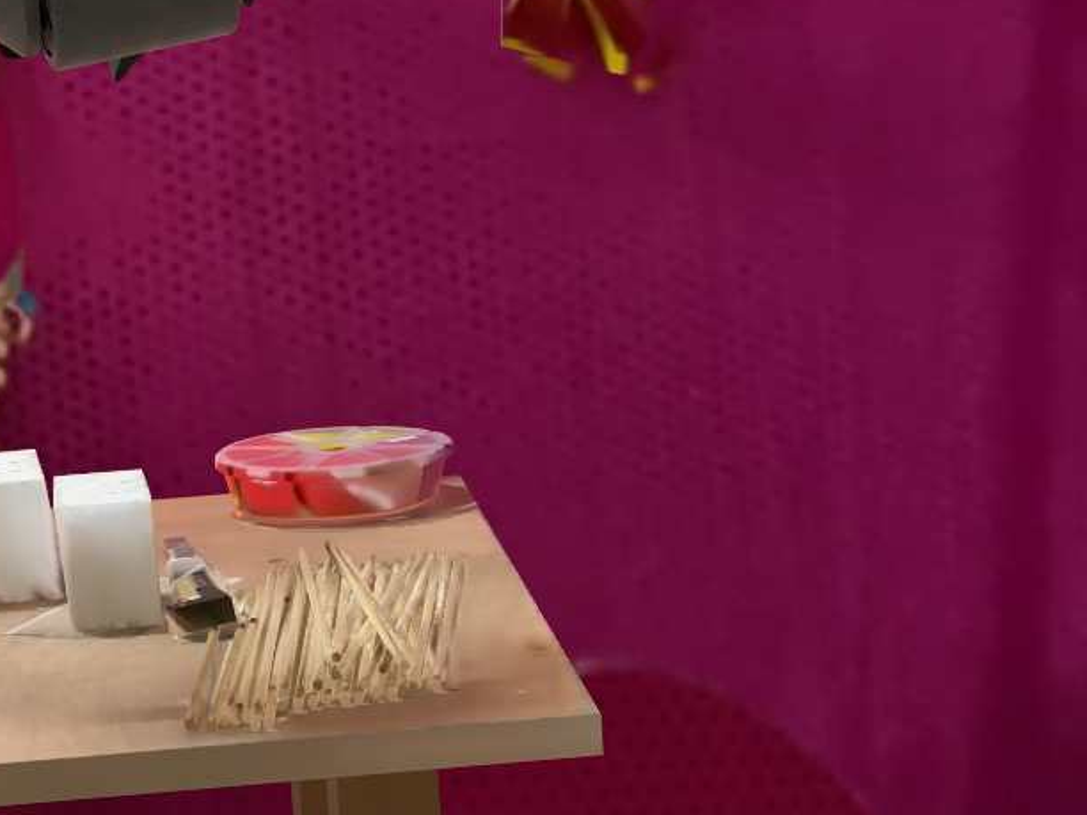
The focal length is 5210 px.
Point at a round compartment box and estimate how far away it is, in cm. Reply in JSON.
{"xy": [327, 460], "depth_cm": 235.0}
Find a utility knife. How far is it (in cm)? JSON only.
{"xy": [198, 588], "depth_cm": 214.7}
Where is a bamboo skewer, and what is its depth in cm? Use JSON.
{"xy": [290, 595], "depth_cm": 215.3}
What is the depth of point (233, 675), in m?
2.02
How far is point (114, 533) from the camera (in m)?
2.14
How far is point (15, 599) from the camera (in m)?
2.22
